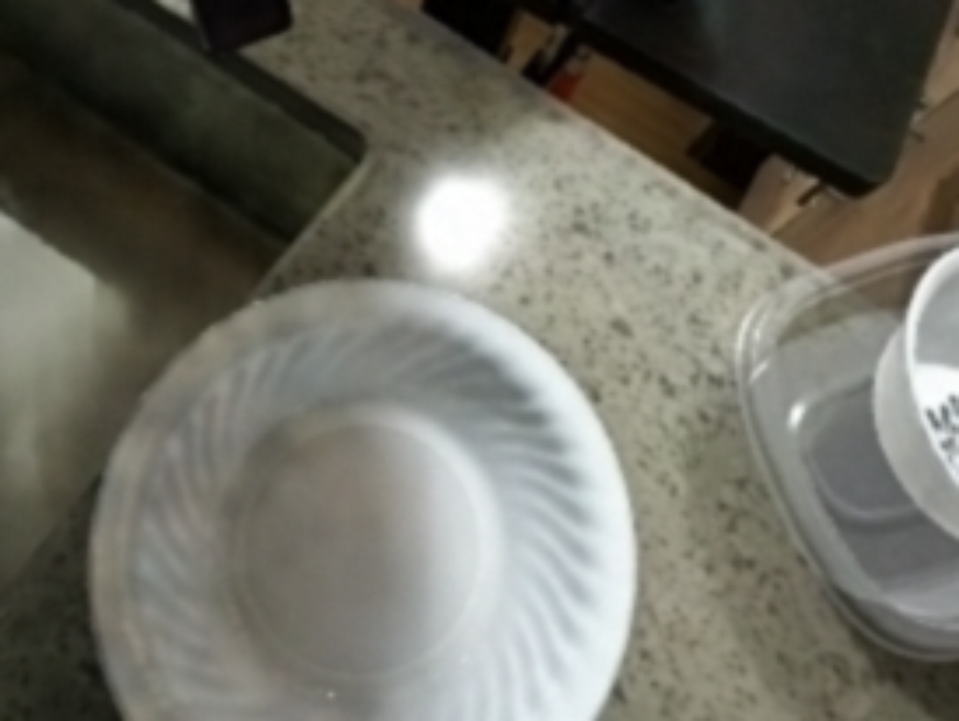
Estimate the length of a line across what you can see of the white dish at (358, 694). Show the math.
Actual size: about 17.9 cm
Edges: (88, 572), (636, 572)
Size in the image = 636 - 88 = 548 px
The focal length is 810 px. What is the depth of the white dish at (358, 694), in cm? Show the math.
Depth = focal length * actual size / size in the image = 810 * 17.9 / 548 = 26.5 cm
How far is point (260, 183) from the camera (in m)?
0.48
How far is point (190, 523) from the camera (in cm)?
28.4
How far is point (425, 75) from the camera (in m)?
0.41
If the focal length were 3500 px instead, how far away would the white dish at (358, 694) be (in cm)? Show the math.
Depth = focal length * actual size / size in the image = 3500 * 17.9 / 548 = 114.3 cm
